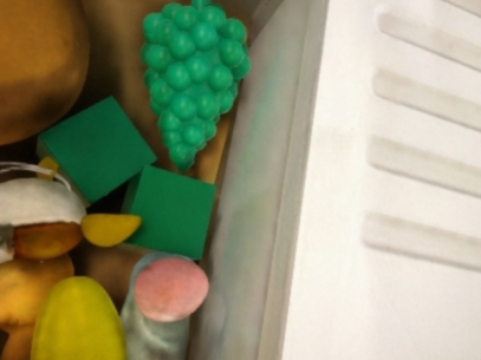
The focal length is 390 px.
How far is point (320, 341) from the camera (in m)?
0.08
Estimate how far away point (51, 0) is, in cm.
11.9
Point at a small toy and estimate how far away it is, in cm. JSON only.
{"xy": [38, 242], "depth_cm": 11.6}
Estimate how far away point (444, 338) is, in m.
0.09
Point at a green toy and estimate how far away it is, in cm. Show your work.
Pixel: (184, 91)
Opposite edges: (144, 85), (249, 70)
Apparent span = √((249 - 144)² + (85 - 70)²) = 106 px
Actual span ≈ 4.5 cm
Distance from the camera = focal length · actual span / apparent span = 390 · 4.5 / 106 = 16.6 cm
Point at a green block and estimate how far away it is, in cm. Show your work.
Pixel: (114, 148)
Opposite edges: (69, 117), (118, 186)
Apparent span = √((118 - 69)² + (186 - 117)²) = 85 px
Actual span ≈ 2.9 cm
Distance from the camera = focal length · actual span / apparent span = 390 · 2.9 / 85 = 13.3 cm
